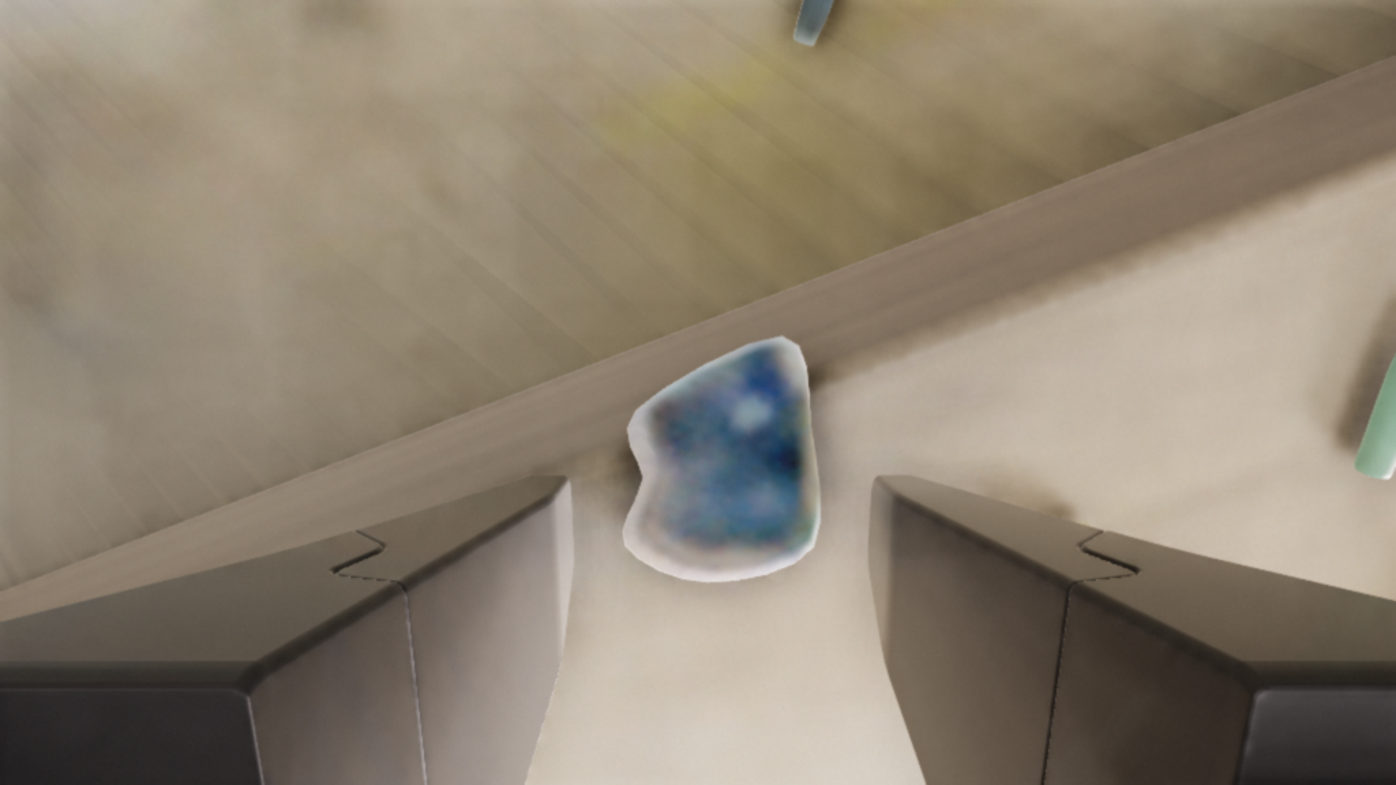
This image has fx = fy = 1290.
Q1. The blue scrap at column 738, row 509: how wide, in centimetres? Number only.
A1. 1.8

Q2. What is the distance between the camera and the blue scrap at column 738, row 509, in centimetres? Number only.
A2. 13.5

